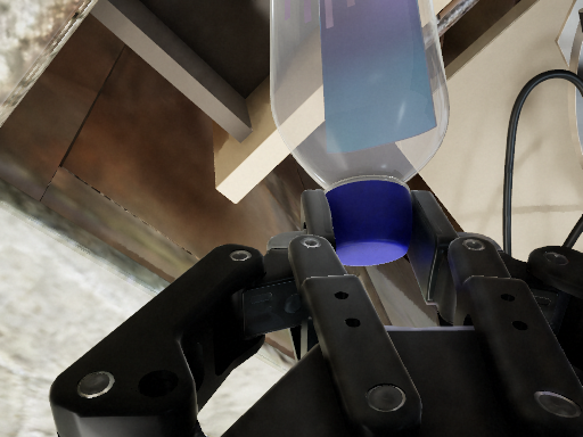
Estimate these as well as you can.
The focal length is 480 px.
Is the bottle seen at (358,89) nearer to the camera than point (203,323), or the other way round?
point (203,323)
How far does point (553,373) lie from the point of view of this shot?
0.078m
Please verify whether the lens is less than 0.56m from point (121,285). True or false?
true
